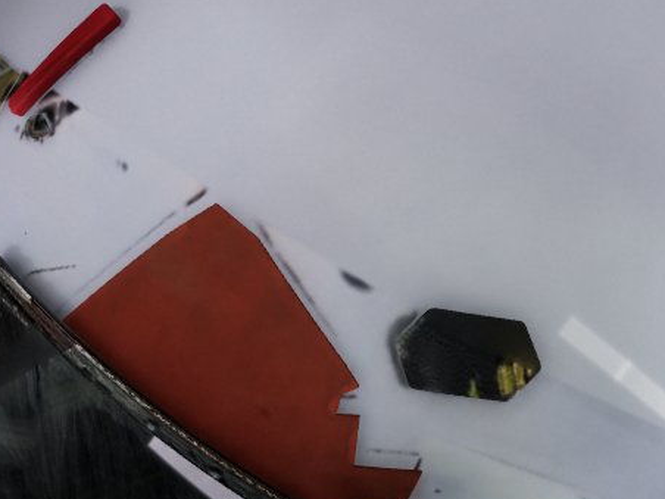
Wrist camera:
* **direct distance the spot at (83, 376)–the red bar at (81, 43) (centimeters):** 15
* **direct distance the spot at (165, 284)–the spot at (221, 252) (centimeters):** 3
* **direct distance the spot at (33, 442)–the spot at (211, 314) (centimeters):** 12
